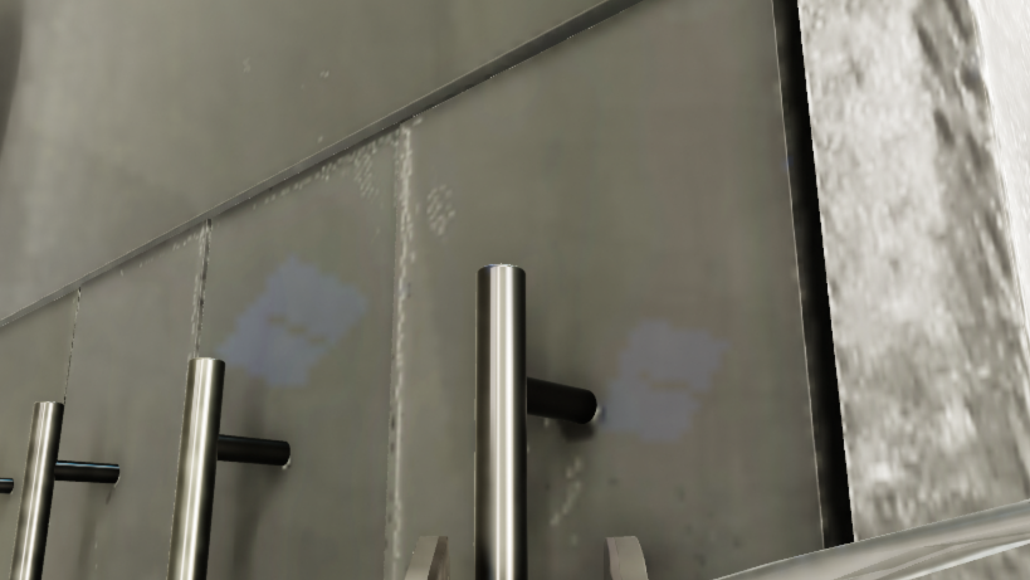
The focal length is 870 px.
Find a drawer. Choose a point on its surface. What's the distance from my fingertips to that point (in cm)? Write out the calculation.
Where the fingertips would meet: at (528, 579), depth: about 19.0 cm
Drawer: at (291, 566), depth: about 29.6 cm
Forward = object depth - fingertip depth = 29.6 - 19.0 = 10.6 cm
Right of the fingertips: about -8.2 cm
Down from the fingertips: about 2.7 cm
Straight-line distance = sqrt(forward^2 + right^2 + down^2) = sqrt(10.6^2 + (-8.2)^2 + 2.7^2) = 13.7 cm
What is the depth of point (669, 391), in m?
0.206
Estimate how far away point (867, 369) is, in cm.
16.1
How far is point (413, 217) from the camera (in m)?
0.286
